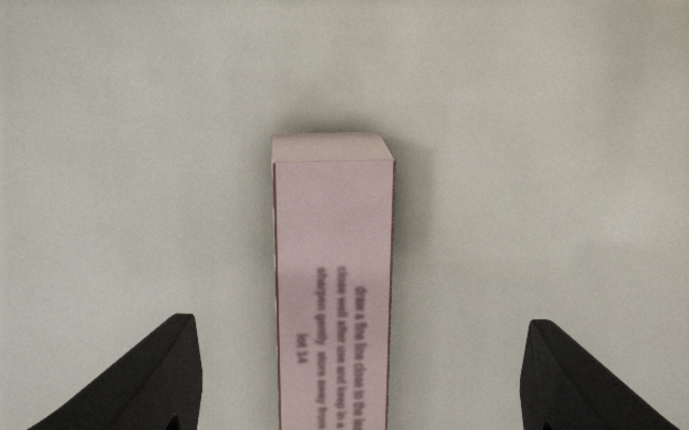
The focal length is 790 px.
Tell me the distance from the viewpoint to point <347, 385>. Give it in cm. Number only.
15
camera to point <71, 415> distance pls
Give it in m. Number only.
0.08
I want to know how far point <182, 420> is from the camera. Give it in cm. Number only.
11
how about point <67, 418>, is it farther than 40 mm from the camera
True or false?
true
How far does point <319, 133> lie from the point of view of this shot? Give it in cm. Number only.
15
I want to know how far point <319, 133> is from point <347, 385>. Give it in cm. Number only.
5
